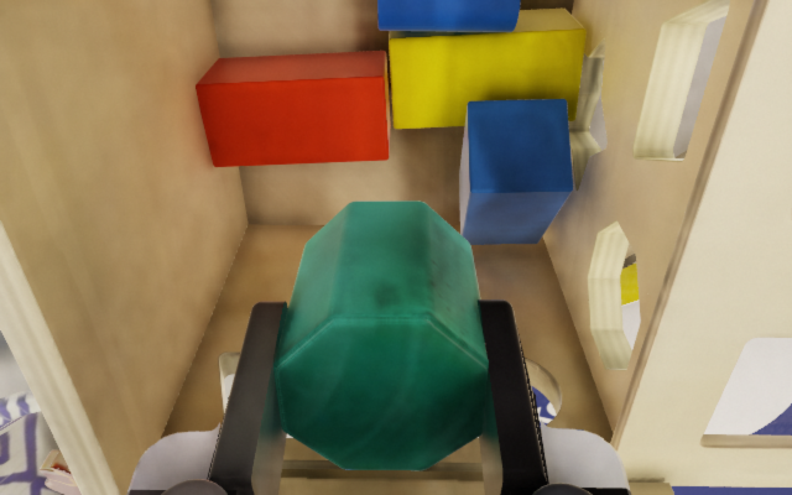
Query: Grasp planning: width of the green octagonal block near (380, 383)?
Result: 1.4 inches
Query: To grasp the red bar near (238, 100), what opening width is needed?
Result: 1.5 inches
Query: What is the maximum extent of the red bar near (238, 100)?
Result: 2.4 inches
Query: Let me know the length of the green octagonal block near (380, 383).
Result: 2.1 inches
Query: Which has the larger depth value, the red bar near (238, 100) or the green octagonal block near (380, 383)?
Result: the red bar
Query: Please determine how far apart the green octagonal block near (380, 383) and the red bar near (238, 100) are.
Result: 4.6 inches
